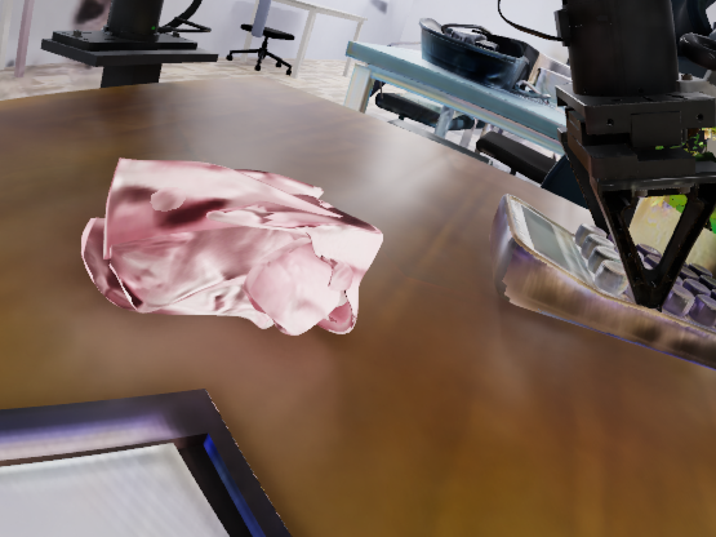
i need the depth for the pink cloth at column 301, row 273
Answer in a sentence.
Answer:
Looking through the camera, the pink cloth at column 301, row 273 is about 20.1 centimeters away.
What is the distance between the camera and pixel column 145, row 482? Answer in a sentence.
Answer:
The camera sees pixel column 145, row 482 at a depth of 12.2 centimeters.
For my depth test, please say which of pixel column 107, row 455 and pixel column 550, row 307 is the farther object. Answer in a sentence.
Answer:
Between pixel column 107, row 455 and pixel column 550, row 307, the greater distance from the camera belongs to pixel column 550, row 307.
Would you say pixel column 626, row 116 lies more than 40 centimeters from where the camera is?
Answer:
No.
